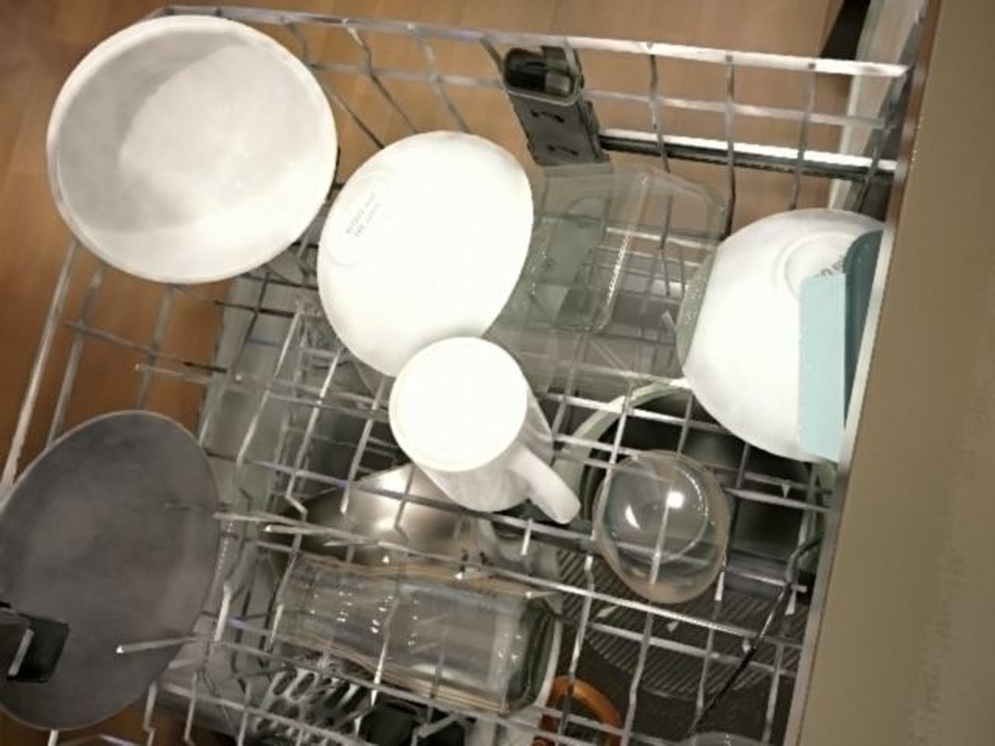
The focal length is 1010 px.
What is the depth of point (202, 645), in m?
1.112
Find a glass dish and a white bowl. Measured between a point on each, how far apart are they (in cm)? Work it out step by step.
Glass dish: pixel (603, 330), depth ≈ 55.1 cm
White bowl: pixel (252, 156), depth ≈ 65.8 cm
Difference in the image plane ≈ 24.8 cm
Depth difference = 65.8 - 55.1 = 10.7 cm
Total distance = √(difference in the image plane² + depth difference²) = √(24.8² + 10.7²) = 27.0 cm
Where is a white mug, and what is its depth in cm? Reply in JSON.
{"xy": [459, 431], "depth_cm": 56.9}
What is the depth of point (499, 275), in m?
0.593
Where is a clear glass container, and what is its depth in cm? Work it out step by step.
Position in the image: (666, 524)
Edges: (592, 526), (729, 526)
Span in pixels = 729 - 592 = 137 px
Actual span ≈ 7.0 cm
Depth = focal length × actual span / span in pixels = 1010 × 7.0 / 137 = 51.6 cm
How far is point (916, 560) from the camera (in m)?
0.314
